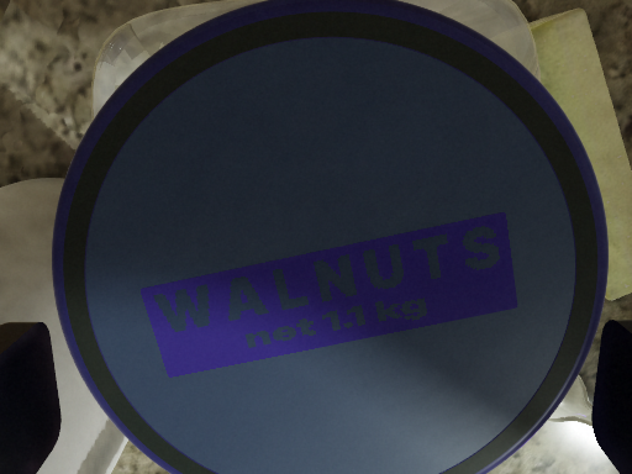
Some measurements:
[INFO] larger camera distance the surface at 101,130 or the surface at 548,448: The surface at 548,448
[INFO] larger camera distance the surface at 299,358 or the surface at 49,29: The surface at 49,29
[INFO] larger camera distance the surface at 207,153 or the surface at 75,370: The surface at 75,370
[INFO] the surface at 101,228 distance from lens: 4.3 inches
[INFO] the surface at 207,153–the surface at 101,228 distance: 1.0 inches
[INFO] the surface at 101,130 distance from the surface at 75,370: 4.1 inches
